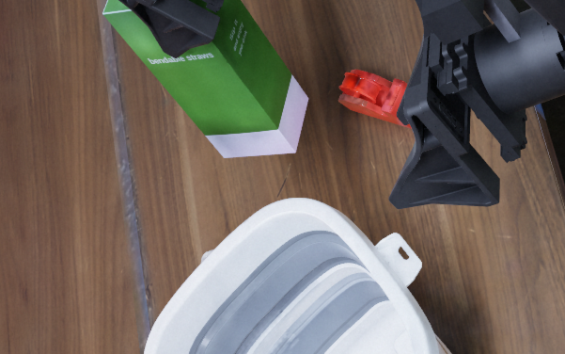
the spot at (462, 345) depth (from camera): 1.04 m.
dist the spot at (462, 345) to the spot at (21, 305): 0.58 m.
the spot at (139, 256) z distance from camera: 1.29 m.
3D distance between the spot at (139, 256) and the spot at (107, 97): 0.22 m.
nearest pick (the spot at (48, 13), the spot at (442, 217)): The spot at (442, 217).
